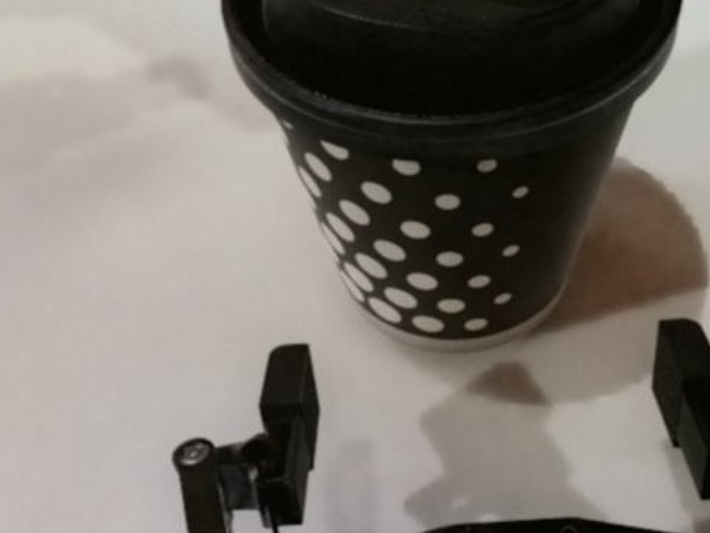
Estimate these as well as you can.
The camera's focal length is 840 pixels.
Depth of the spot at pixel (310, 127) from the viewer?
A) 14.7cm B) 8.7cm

A) 14.7cm

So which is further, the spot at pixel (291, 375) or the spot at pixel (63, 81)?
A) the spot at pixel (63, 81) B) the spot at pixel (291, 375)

A) the spot at pixel (63, 81)

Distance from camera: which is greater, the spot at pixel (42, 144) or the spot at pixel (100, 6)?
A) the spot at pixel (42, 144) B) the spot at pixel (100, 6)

B) the spot at pixel (100, 6)

